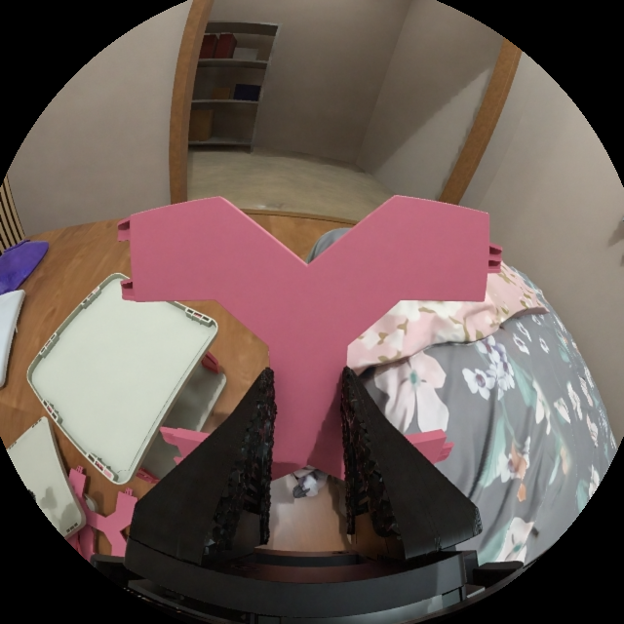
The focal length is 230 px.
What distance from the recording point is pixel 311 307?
0.285ft

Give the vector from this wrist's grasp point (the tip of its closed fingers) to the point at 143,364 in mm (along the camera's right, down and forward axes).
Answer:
(-230, 43, 154)

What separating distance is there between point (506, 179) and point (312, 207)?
1.225 metres

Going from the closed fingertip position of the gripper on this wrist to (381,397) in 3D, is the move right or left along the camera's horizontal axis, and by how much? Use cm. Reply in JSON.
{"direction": "right", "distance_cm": 8.5}

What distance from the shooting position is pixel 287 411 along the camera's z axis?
9.9cm

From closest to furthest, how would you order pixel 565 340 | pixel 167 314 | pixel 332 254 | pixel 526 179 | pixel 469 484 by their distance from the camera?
pixel 332 254
pixel 469 484
pixel 167 314
pixel 565 340
pixel 526 179

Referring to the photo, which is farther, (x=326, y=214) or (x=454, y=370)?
(x=326, y=214)

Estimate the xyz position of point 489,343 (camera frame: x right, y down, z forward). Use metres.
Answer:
(0.332, 0.059, 0.340)

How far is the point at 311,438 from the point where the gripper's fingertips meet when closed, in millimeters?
35

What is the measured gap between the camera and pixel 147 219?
0.077 m

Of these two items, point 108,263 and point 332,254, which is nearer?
point 332,254

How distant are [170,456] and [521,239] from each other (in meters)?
1.684

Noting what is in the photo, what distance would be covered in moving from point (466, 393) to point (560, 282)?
3.736 ft

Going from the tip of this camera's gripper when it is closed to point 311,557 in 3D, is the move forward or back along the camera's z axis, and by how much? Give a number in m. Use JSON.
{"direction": "back", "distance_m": 0.053}

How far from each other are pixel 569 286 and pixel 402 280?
4.416ft

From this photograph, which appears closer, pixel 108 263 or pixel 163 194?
pixel 108 263

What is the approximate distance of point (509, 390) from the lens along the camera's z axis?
0.275 metres

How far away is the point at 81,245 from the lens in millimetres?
592

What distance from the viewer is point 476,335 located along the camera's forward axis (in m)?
0.324

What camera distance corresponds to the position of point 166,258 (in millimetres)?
82

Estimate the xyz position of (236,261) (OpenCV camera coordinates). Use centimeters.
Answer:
(-2.8, -1.9, 8.2)

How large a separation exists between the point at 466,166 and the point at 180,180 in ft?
4.795

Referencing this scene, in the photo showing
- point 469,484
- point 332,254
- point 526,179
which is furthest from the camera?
point 526,179

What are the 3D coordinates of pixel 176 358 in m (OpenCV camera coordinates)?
(-0.185, 0.064, 0.276)

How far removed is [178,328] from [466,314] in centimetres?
45.8

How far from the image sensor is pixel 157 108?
47.8cm

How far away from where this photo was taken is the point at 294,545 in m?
0.259
